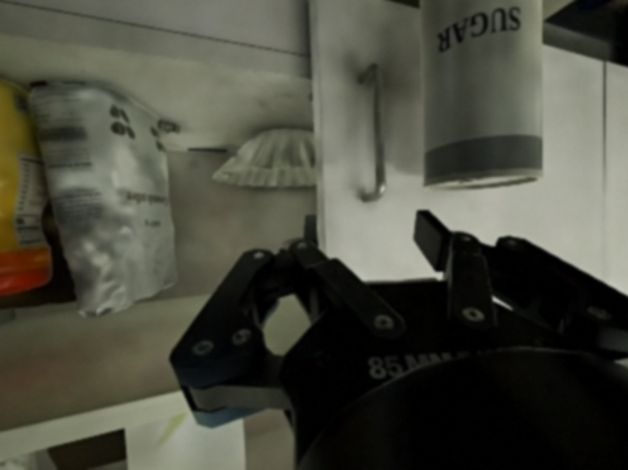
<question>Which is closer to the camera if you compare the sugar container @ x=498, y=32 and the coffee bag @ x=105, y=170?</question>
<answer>The sugar container, I think.</answer>
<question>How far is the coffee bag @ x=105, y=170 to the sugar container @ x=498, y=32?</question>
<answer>Around 12.1 inches.</answer>
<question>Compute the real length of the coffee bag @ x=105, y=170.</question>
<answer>About 7.7 inches.</answer>
